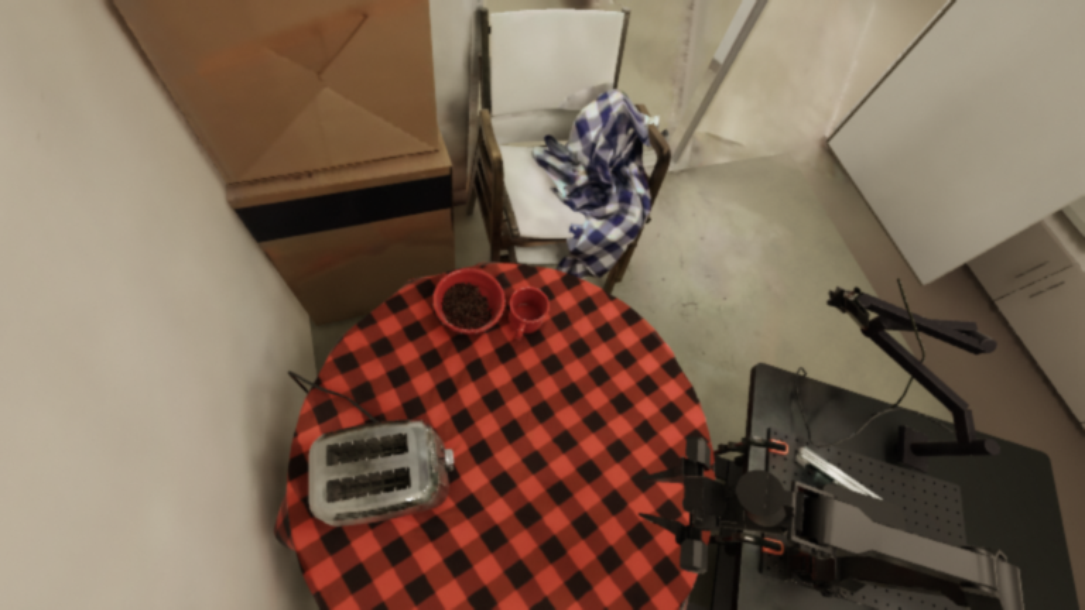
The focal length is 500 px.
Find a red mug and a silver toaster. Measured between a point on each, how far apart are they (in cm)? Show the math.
Red mug: at (533, 311), depth ≈ 122.4 cm
Silver toaster: at (345, 480), depth ≈ 88.0 cm
Gap across the image ≈ 43.9 cm
Depth gap = 122.4 - 88.0 = 34.4 cm
Straight-line distance = sqrt(gap across the image^2 + depth gap^2) = sqrt(43.9^2 + 34.4^2) = 55.8 cm
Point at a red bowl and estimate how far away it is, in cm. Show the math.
Pixel: (485, 280)
Opposite edges: (432, 300), (504, 300)
Apparent size = 504 - 432 = 72 px
True size ≈ 16.4 cm
Depth = focal length * true size / apparent size = 500 * 16.4 / 72 = 113.9 cm
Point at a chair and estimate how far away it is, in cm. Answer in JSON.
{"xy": [527, 72], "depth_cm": 156.0}
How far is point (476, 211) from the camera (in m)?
2.23
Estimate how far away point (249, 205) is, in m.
1.26
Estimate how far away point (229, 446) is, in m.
0.94
